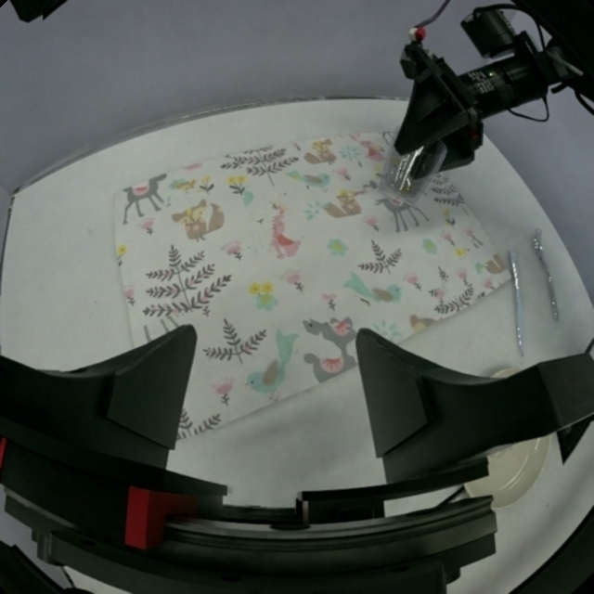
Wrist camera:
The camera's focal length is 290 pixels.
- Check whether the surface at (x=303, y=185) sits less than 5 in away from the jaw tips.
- Nope
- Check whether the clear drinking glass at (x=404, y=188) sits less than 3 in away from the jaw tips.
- Nope
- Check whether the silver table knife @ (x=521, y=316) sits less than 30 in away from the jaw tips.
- Yep
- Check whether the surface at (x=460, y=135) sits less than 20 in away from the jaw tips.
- Yep
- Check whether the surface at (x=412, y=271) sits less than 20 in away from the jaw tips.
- Yep
